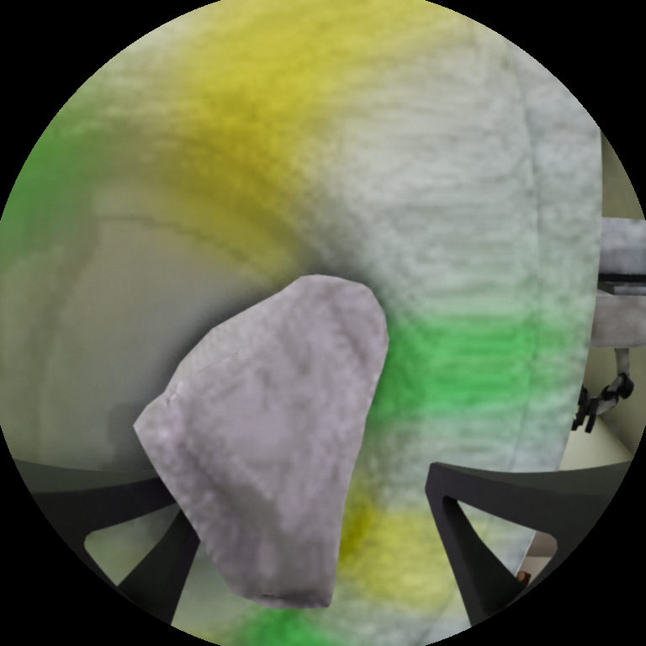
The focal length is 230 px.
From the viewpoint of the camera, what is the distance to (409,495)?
155mm

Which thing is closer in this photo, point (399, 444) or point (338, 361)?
point (338, 361)

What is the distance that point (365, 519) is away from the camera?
14.9cm

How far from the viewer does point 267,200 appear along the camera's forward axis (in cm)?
9.1

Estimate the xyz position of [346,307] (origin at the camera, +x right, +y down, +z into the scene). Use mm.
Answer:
(12, -8, 117)

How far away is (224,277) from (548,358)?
0.718 feet

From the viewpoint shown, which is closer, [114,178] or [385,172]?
[114,178]

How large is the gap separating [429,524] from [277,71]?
30.5 cm

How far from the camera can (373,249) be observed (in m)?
0.13

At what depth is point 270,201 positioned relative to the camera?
0.09m

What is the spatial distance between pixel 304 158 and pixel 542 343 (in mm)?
197

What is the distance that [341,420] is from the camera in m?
0.09

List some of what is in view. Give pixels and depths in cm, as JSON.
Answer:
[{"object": "mauve slab", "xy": [257, 394], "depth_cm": 5.3}]

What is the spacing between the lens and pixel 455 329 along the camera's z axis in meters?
0.14

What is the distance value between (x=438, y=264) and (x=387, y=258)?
0.106 feet

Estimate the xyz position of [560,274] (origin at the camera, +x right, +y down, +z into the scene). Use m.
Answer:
(0.157, -0.032, 0.095)

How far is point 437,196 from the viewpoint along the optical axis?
9.8 centimetres

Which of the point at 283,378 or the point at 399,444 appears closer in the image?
the point at 283,378
